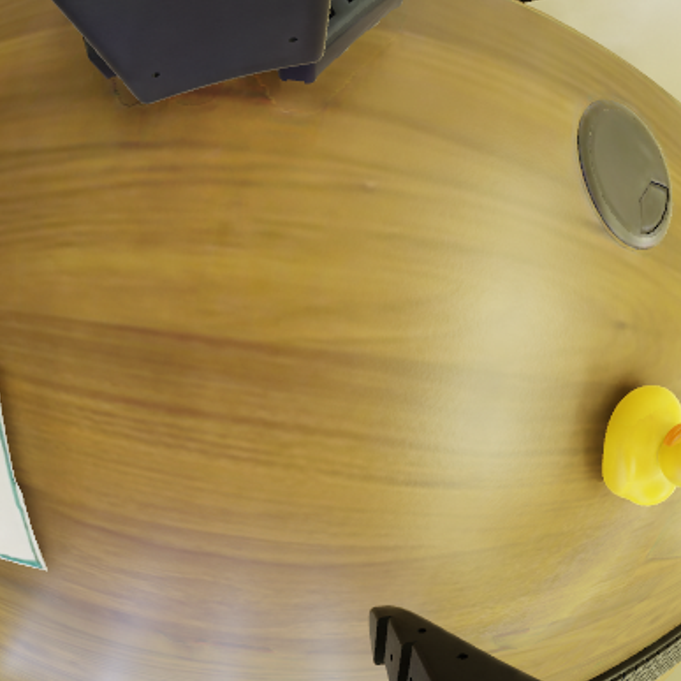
Given the spot at 592,27 and the cable grommet cover located at 611,187, the farther one from the lens is the spot at 592,27.
Given the yellow duck toy located at 653,432 and the spot at 468,615, the farther one from the lens is the spot at 468,615.
The straight-line distance between the cable grommet cover located at 611,187 and the yellow duck toy located at 653,432 is ten centimetres.
From where the picture was taken, the spot at 226,345 is about twelve centimetres away.
The estimated distance from the spot at 488,453 to the spot at 178,440 is eleven centimetres.
